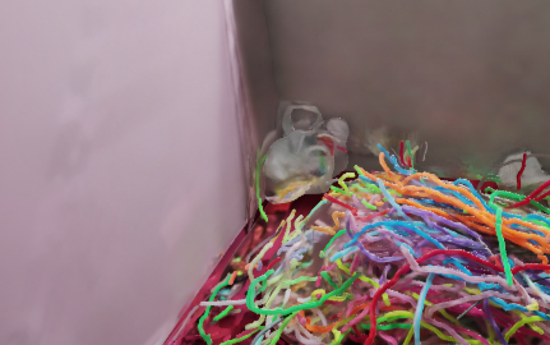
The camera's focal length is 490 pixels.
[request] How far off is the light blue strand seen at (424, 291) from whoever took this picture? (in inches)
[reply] 20.2 inches
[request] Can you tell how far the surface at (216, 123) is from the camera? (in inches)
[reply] 29.3 inches
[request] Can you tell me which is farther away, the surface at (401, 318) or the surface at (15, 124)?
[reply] the surface at (401, 318)
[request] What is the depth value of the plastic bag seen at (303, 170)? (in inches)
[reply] 32.7 inches
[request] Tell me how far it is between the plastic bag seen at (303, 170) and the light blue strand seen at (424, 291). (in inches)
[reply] 14.2 inches
